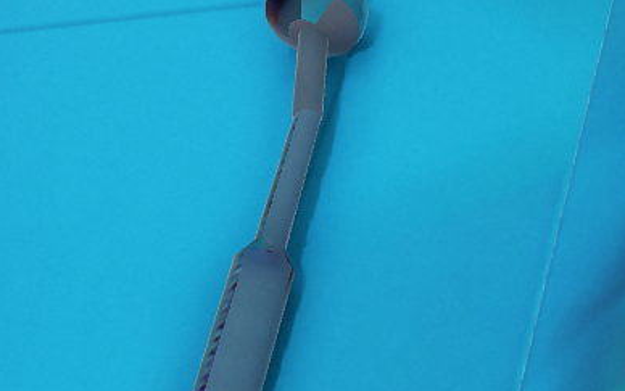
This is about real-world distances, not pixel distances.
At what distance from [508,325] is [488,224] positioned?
0.85 inches

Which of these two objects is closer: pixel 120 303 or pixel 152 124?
pixel 120 303

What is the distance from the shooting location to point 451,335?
13.02 inches

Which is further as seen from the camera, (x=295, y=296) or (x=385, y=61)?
(x=385, y=61)

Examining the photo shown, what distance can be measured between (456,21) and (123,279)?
7.6 cm

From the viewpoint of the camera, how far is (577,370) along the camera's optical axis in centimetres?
31.5

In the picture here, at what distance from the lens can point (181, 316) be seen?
35.7 centimetres

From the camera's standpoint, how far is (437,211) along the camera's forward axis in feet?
1.143

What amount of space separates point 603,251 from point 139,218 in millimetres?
92

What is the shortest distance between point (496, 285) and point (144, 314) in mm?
66

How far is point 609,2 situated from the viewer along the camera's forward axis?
0.362 m

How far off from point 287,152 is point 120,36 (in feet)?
0.223

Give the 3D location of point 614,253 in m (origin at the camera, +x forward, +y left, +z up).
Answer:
(0.326, -0.048, -0.009)

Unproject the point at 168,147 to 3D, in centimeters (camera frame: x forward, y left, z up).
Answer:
(38.5, 2.7, 0.9)

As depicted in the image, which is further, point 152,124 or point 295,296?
point 152,124

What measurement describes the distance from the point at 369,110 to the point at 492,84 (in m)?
0.023

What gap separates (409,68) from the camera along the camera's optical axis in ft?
1.221

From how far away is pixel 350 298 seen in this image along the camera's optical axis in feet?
1.129

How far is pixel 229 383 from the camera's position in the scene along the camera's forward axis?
0.330 metres

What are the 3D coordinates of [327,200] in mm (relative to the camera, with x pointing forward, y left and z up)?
(360, -3, -1)

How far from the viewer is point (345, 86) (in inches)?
14.81
